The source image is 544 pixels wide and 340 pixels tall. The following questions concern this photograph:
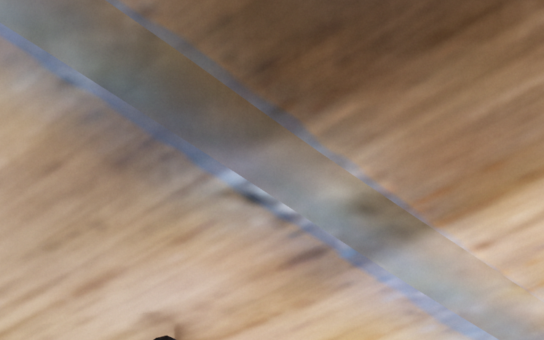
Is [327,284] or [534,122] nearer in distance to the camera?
[534,122]

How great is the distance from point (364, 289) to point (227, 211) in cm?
3.8

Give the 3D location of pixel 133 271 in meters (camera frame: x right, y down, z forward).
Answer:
(-0.027, 0.019, 0.202)

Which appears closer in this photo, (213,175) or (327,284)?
(213,175)

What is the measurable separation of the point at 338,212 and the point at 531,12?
5.4 cm

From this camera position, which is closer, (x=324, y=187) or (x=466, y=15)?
(x=466, y=15)

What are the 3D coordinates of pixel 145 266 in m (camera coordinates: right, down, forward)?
(-0.024, 0.019, 0.201)

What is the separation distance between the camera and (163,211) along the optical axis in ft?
0.615

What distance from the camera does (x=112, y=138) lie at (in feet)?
0.560

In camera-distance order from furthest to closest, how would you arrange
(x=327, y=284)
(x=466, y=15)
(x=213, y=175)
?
(x=327, y=284) → (x=213, y=175) → (x=466, y=15)

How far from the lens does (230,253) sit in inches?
7.83

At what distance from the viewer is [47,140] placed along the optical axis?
0.559ft

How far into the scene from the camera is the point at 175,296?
210 millimetres

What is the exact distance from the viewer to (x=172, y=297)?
21.1 cm

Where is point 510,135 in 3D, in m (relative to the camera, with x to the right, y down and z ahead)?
(0.039, -0.006, 0.175)

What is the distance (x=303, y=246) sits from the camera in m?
0.198

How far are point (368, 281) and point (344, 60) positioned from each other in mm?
64

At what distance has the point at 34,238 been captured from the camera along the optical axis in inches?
7.57

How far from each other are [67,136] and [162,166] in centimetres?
1.7

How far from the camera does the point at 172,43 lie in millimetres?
154

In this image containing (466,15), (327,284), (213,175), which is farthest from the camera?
(327,284)

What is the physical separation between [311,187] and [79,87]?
0.150ft
